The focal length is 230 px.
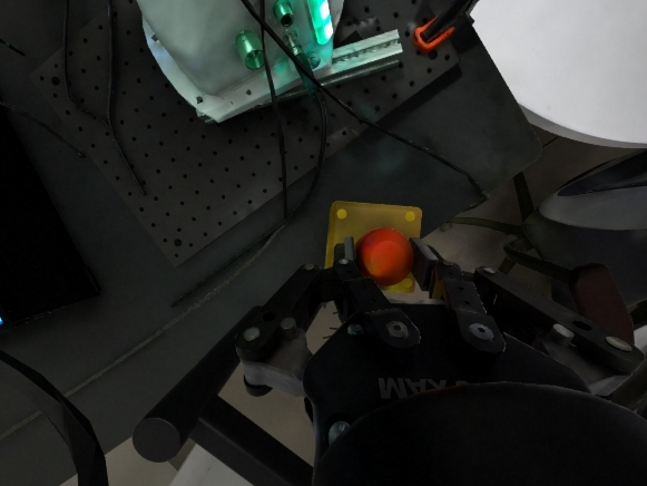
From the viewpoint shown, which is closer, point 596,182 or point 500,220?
point 596,182

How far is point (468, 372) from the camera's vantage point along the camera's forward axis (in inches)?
2.55

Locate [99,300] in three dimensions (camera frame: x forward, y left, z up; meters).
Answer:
(0.345, 0.326, -0.085)

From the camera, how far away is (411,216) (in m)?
0.178

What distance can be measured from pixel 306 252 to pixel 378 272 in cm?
18.1

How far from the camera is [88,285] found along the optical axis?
0.332 metres

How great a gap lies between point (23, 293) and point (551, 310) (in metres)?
0.467

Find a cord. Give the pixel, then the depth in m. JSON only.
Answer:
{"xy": [65, 71], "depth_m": 0.297}

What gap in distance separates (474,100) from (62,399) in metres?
0.413

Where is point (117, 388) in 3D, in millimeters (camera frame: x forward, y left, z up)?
(357, 313, -224)

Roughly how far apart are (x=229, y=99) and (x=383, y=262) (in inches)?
9.84

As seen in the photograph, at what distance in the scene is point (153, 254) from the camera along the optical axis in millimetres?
332

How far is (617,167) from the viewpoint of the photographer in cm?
55.4

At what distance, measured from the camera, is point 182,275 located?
0.332m

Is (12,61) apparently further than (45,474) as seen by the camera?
No

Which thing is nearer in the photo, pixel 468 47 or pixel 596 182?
pixel 468 47

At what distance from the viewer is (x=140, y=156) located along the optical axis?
310 millimetres

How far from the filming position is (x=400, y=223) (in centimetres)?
17.9
